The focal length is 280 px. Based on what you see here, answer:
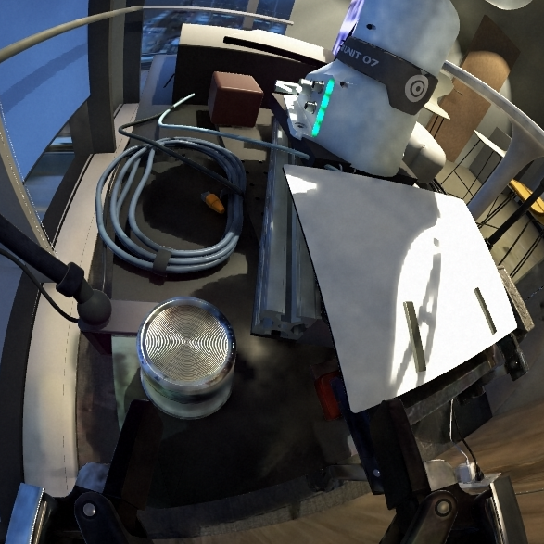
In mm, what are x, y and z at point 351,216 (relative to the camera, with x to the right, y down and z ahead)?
(68, -47, 226)

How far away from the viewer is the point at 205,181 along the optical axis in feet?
1.046

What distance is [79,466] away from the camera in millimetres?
603

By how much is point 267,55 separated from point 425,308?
47.9 cm

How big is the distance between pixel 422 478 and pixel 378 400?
108 mm

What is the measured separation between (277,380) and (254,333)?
0.042m

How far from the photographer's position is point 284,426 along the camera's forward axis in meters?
0.186

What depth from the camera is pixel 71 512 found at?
4.4 centimetres

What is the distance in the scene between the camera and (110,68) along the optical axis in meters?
1.073

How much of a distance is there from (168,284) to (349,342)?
0.154 meters

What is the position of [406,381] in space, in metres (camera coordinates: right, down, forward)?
(0.097, 0.078, 0.173)

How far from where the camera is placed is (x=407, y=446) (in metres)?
0.068

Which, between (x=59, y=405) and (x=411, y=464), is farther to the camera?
(x=59, y=405)

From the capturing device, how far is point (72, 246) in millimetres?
1049

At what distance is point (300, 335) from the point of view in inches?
8.38

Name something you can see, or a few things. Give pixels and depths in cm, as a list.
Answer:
- reddish-brown box (241, 100): 36.4 cm
- cable coil (199, 260): 23.0 cm
- round metal can (201, 342): 13.9 cm

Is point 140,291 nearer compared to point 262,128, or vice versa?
point 140,291

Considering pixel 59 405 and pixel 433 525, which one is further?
pixel 59 405
